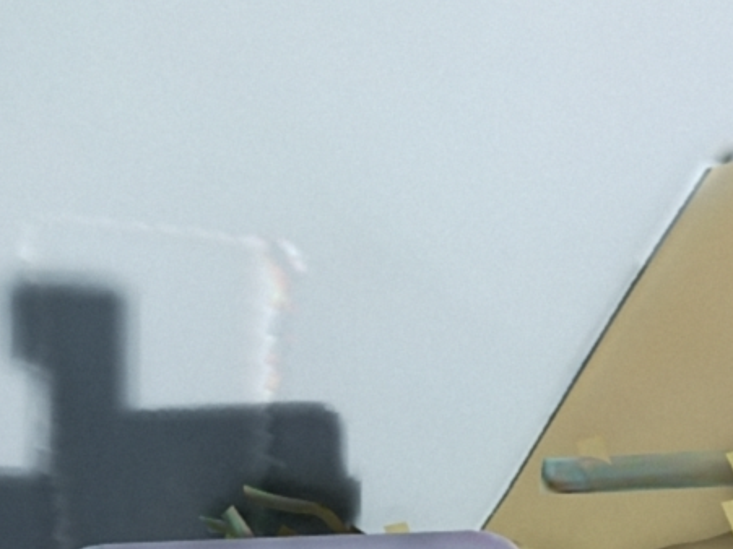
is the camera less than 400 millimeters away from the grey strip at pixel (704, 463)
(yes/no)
Yes.
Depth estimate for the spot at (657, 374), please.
194 millimeters.
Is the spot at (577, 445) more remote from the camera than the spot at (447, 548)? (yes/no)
Yes.
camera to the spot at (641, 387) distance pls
195 millimeters.
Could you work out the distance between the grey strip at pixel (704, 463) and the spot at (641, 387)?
38 millimeters.
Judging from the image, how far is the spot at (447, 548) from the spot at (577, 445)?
118 millimeters.
